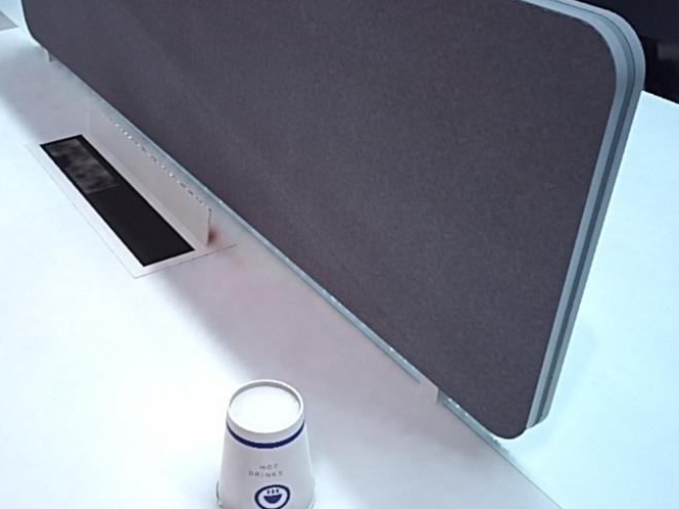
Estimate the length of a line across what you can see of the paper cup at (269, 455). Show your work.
Actual size ≈ 6.3 cm
Opposite edges: (221, 455), (310, 455)
Apparent size = 310 - 221 = 89 px
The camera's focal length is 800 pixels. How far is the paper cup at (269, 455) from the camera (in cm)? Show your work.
Depth = focal length · actual size / apparent size = 800 · 6.3 / 89 = 56.6 cm
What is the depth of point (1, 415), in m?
0.682
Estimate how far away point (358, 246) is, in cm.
69.5
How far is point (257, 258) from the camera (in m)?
0.860
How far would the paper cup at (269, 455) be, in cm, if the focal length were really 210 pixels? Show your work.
Depth = focal length · actual size / apparent size = 210 · 6.3 / 89 = 14.9 cm
